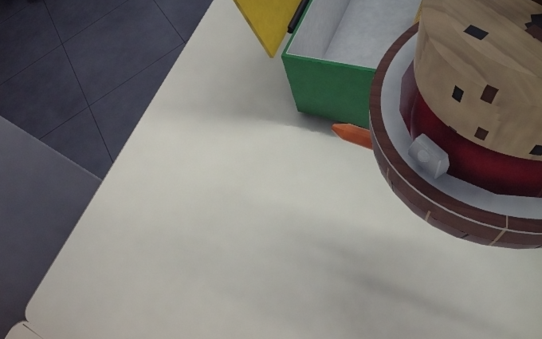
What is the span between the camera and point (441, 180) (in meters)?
0.087

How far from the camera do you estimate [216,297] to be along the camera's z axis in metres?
0.246

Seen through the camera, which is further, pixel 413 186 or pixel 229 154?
pixel 229 154

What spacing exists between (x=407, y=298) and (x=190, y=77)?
0.258 m

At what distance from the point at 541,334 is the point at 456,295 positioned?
1.68 inches

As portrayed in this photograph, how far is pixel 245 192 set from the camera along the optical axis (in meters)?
0.276

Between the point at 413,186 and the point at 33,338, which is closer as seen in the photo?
the point at 413,186

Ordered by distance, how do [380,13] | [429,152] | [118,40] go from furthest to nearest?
1. [118,40]
2. [380,13]
3. [429,152]

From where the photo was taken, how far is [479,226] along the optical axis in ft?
0.274

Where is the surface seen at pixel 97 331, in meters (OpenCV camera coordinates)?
(-0.124, 0.116, 0.256)

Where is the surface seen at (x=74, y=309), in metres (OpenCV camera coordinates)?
(-0.148, 0.105, 0.268)

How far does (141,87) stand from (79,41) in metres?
0.524

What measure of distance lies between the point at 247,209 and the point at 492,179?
0.196 meters

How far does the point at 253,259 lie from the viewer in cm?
25.2

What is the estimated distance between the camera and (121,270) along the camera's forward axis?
0.273 m

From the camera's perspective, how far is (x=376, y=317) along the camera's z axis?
0.718ft

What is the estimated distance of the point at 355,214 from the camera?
24.9 centimetres

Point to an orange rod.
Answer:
[351, 132]
